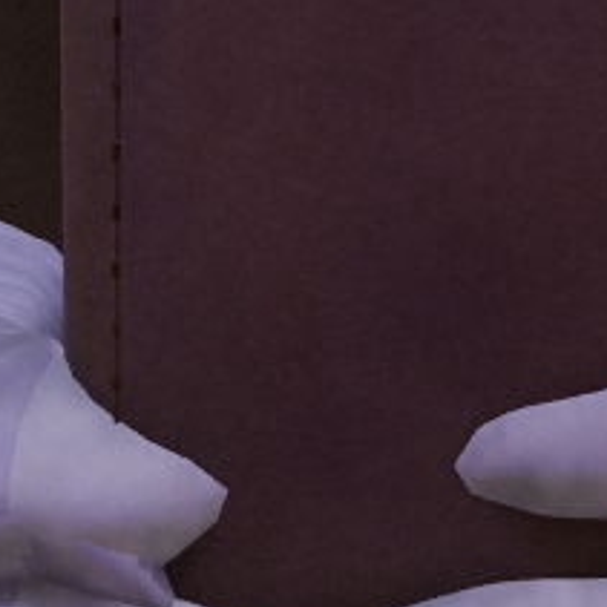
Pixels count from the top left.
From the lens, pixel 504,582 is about 15.2 cm away.
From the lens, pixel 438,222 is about 14.2 cm away.
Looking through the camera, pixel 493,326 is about 14.5 cm away.
